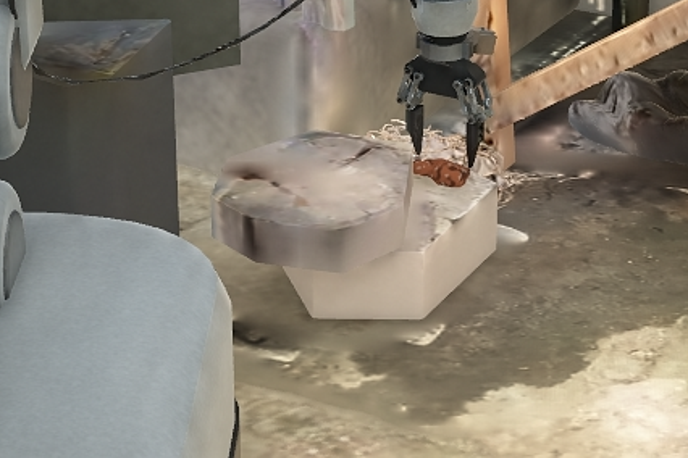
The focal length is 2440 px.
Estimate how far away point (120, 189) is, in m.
2.494
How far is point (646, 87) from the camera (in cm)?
305.1
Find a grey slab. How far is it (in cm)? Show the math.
Position in the image: (286, 220)
Endpoints: (215, 185), (408, 213)
Size in pixels = √((408 − 215)² + (213 − 185)²) = 195 px
True size ≈ 21.9 cm
Depth = focal length × true size ÷ size in pixels = 2440 × 21.9 ÷ 195 = 274.0 cm
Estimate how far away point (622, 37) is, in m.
2.873
